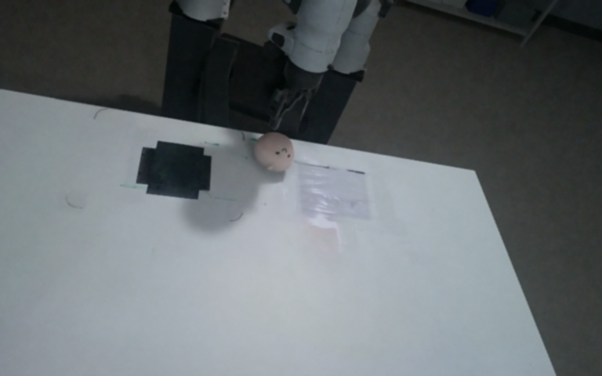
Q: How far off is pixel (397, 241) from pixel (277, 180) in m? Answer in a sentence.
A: Pixel (277, 180) and pixel (397, 241) are 0.311 m apart.
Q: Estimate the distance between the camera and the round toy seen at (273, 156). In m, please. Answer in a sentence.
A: The camera sees the round toy seen at (273, 156) at a depth of 1.076 m.
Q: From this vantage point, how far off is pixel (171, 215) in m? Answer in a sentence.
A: Seen from the camera, pixel (171, 215) lies at a depth of 0.972 m.
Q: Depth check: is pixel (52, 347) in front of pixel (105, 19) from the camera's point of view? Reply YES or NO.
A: YES
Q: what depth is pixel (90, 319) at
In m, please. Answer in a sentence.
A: Looking through the camera, pixel (90, 319) is about 0.798 m away.
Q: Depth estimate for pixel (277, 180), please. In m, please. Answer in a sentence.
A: In this image, the depth of pixel (277, 180) is roughly 1.119 m.
